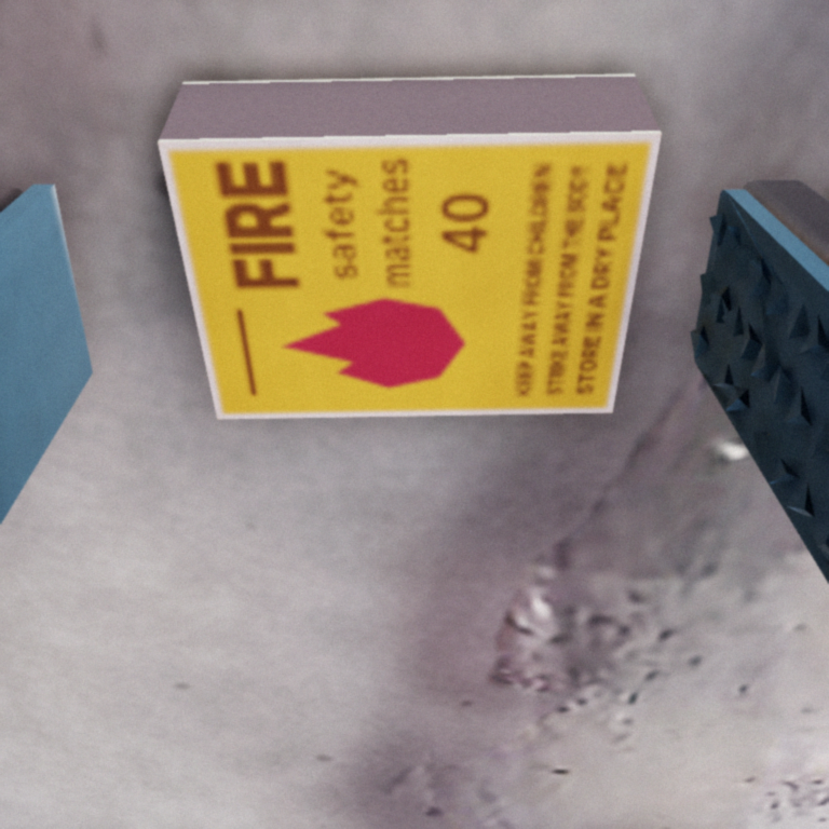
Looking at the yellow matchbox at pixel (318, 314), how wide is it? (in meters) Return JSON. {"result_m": 0.048}
